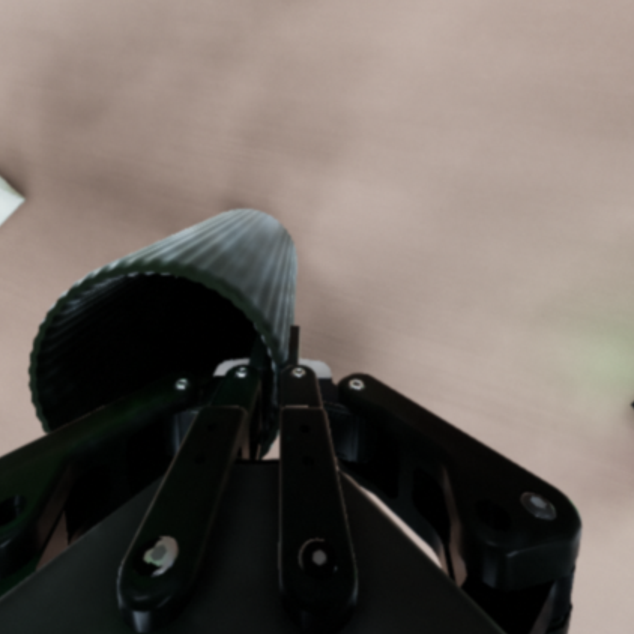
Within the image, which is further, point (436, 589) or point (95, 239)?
point (95, 239)

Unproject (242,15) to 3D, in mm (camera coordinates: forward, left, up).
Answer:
(234, 69, 280)

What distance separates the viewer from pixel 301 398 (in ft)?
0.346

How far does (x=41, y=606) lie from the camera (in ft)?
0.204

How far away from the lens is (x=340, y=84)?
0.268 m

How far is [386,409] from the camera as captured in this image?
10.3cm

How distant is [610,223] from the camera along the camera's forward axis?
0.349 meters

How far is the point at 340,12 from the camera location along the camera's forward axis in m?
0.240

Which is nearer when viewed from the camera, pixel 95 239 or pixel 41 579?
pixel 41 579

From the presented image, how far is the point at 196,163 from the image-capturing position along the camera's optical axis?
0.291m

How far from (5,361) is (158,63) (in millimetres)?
364

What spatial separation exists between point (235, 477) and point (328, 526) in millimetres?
25

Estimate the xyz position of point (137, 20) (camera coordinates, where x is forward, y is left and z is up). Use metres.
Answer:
(0.228, 0.167, 0.276)

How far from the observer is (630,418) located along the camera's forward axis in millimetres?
455

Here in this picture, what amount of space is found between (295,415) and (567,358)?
424 millimetres

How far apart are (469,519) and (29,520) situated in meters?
0.082

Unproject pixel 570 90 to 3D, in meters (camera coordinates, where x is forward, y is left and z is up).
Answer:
(0.287, -0.239, 0.223)

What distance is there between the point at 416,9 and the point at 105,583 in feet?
1.283

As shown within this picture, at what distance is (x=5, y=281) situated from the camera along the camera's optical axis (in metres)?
0.331

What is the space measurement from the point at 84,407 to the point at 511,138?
1.280 feet
